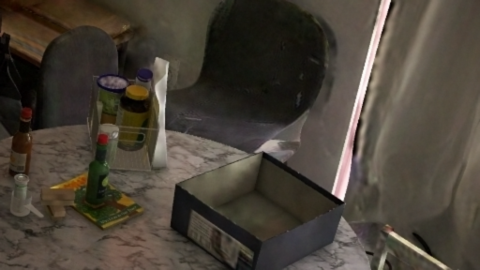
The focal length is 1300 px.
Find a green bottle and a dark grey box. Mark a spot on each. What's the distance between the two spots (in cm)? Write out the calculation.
Green bottle: pixel (97, 180), depth ≈ 299.0 cm
Dark grey box: pixel (256, 196), depth ≈ 321.2 cm
Difference in the image plane ≈ 37.1 cm
Depth difference = 321.2 - 299.0 = 22.2 cm
Distance = √(difference in the image plane² + depth difference²) = √(37.1² + 22.2²) = 43.2 cm
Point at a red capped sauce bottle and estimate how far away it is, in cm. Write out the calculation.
Position in the image: (22, 142)
Opposite edges: (11, 145), (32, 147)
Apparent size = √((32 - 11)² + (147 - 145)²) = 21 px
Real size ≈ 5.0 cm
Depth = focal length × real size / apparent size = 1300 × 5.0 / 21 = 309.5 cm
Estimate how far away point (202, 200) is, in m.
3.08
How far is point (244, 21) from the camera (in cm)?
422.4
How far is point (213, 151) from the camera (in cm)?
336.9
